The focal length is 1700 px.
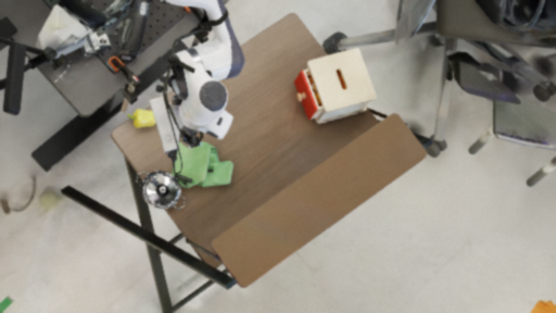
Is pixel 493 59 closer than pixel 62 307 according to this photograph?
No

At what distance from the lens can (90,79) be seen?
4468 millimetres

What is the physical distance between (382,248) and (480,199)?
37.0 centimetres

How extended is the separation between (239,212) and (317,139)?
0.994 feet

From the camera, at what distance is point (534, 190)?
5.430 m

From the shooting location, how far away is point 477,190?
17.680 ft

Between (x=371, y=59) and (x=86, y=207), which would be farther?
(x=371, y=59)

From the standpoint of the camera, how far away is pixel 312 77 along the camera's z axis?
4502 mm

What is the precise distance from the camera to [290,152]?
178.59 inches

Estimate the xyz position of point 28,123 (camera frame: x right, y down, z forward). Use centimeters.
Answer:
(-75.6, -10.1, 514.7)

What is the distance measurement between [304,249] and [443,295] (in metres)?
0.458

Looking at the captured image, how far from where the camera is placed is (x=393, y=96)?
5.426m

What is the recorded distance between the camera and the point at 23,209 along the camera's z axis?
5065 mm

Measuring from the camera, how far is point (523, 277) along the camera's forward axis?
5.334 m

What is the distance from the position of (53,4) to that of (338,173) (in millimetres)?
878

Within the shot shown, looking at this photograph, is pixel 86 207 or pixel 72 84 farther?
pixel 86 207

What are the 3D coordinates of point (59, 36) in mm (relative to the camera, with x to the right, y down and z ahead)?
(-561, -308, 4349)
